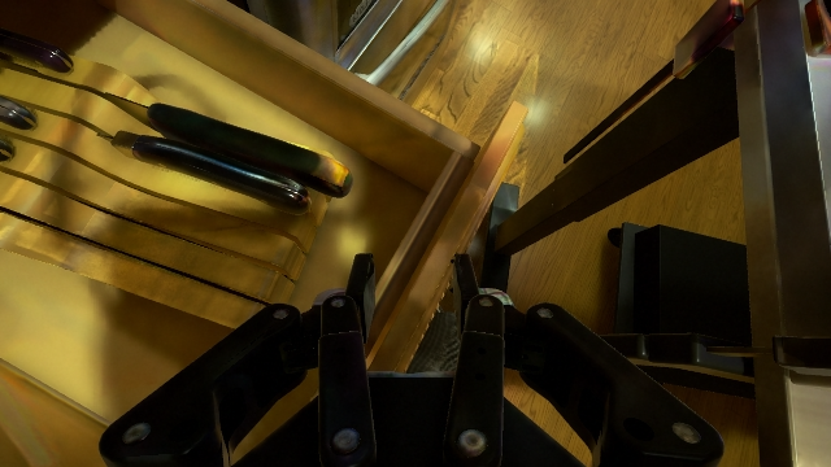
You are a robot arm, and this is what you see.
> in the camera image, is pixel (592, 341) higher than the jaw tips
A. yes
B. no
B. no
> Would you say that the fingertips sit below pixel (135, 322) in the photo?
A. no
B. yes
A. no
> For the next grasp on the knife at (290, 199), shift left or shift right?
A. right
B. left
B. left
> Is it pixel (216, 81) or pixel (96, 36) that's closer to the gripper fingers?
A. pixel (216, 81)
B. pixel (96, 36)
A. pixel (216, 81)
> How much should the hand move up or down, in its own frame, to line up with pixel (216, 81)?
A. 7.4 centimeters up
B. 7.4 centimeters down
A. 7.4 centimeters up
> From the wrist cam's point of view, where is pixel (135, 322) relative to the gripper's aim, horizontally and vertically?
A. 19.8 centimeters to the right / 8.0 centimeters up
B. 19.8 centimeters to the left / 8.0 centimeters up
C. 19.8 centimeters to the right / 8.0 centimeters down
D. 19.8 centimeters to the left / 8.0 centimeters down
D. 19.8 centimeters to the left / 8.0 centimeters down
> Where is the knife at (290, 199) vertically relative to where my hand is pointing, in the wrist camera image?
1.2 centimeters up
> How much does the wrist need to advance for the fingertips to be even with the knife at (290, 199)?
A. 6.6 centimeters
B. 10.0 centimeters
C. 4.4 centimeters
A. 6.6 centimeters
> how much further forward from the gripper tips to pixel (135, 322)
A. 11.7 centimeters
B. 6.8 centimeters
B. 6.8 centimeters
